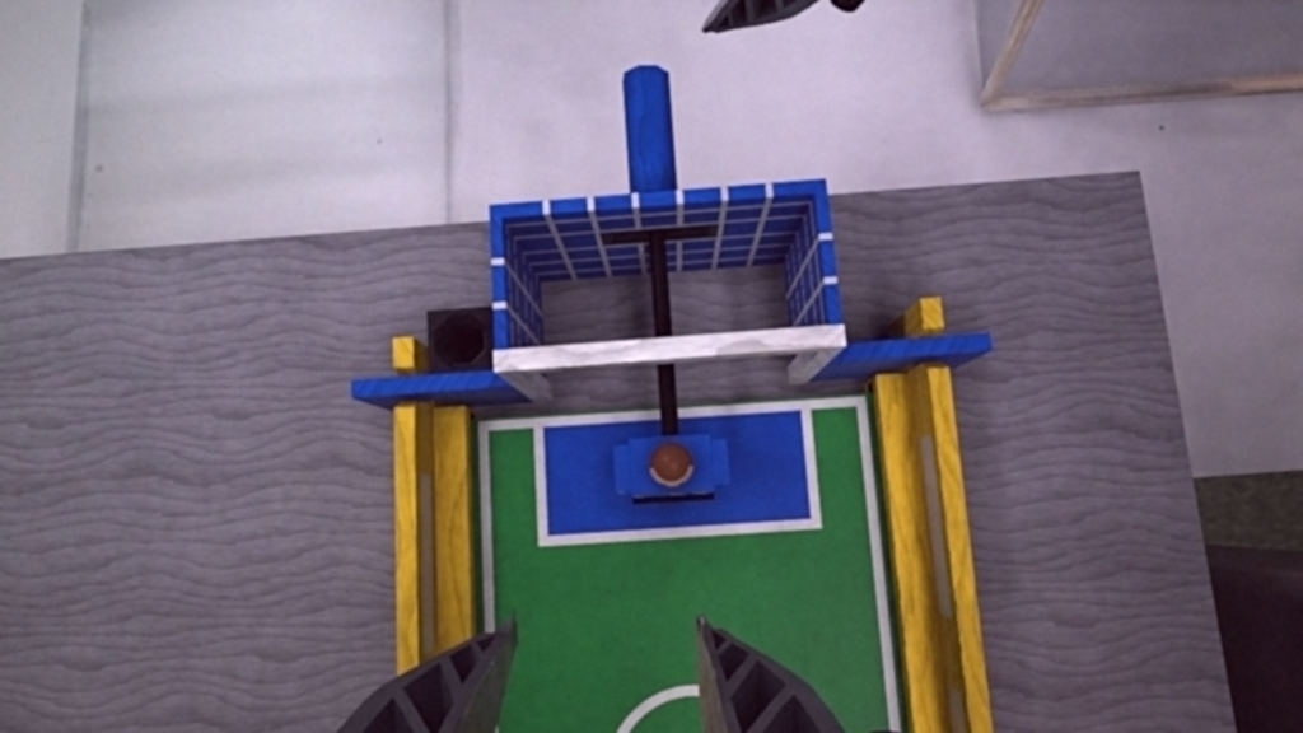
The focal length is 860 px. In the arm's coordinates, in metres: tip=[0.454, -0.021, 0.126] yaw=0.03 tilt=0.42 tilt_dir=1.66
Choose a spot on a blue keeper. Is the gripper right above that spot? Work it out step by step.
Blue keeper: at (695, 458)
Going straight down, the gripper lands at: (630, 562)
Error right in the image ≈ 0.021 m
Error up in the image ≈ 0.030 m
Image right, in the arm's axes = (cos(yaw), sin(yaw)) = (cos(0.03), sin(0.03)) = (1.000, 0.030)
Image up, in the arm's axes = (-sin(yaw), cos(yaw)) = (-0.030, 1.000)
Move = error right × image right + error up × image up = 0.021 × (1.000, 0.030) + 0.030 × (-0.030, 1.000) = (0.020, 0.031) m
Goal = tip + move = (0.454, -0.021) + (0.020, 0.031) = (0.474, 0.010) m
Length of the move = √(0.020² + 0.031²) = 0.037 m
Lined up (within 0.02 m)? 0.037 ≥ 0.02, so no
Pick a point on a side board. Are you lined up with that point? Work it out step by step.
Side board: at (420, 561)
Going straight down, the gripper lands at: (630, 562)
Error right in the image ≈ -0.059 m
Error up in the image ≈ 0.002 m
Image right, in the arm's axes = (cos(yaw), sin(yaw)) = (cos(0.03), sin(0.03)) = (1.000, 0.030)
Image up, in the arm's axes = (-sin(yaw), cos(yaw)) = (-0.030, 1.000)
Move = error right × image right + error up × image up = -0.059 × (1.000, 0.030) + 0.002 × (-0.030, 1.000) = (-0.059, 0.000) m
Goal = tip + move = (0.454, -0.021) + (-0.059, 0.000) = (0.395, -0.021) m
Length of the move = √((-0.059)² + 0.000²) = 0.059 m
Lined up (within 0.02 m)? 0.059 ≥ 0.02, so no
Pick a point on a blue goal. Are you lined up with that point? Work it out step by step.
Blue goal: at (471, 355)
Going straight down, the gripper lands at: (630, 562)
Error right in the image ≈ -0.054 m
Error up in the image ≈ 0.068 m
Image right, in the arm's axes = (cos(yaw), sin(yaw)) = (cos(0.03), sin(0.03)) = (1.000, 0.030)
Image up, in the arm's axes = (-sin(yaw), cos(yaw)) = (-0.030, 1.000)
Move = error right × image right + error up × image up = -0.054 × (1.000, 0.030) + 0.068 × (-0.030, 1.000) = (-0.056, 0.066) m
Goal = tip + move = (0.454, -0.021) + (-0.056, 0.066) = (0.398, 0.045) m
Length of the move = √((-0.056)² + 0.066²) = 0.087 m
Lined up (within 0.02 m)? 0.087 ≥ 0.02, so no
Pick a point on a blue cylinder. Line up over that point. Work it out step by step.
Blue cylinder: at (641, 159)
Going straight down, the gripper lands at: (630, 562)
Error right in the image ≈ 0.006 m
Error up in the image ≈ 0.118 m
Image right, in the arm's axes = (cos(yaw), sin(yaw)) = (cos(0.03), sin(0.03)) = (1.000, 0.030)
Image up, in the arm's axes = (-sin(yaw), cos(yaw)) = (-0.030, 1.000)
Move = error right × image right + error up × image up = 0.006 × (1.000, 0.030) + 0.118 × (-0.030, 1.000) = (0.002, 0.118) m
Goal = tip + move = (0.454, -0.021) + (0.002, 0.118) = (0.456, 0.097) m
Length of the move = √(0.002² + 0.118²) = 0.118 m
Lined up before the move (within 0.02 m)? 0.118 ≥ 0.02, so no
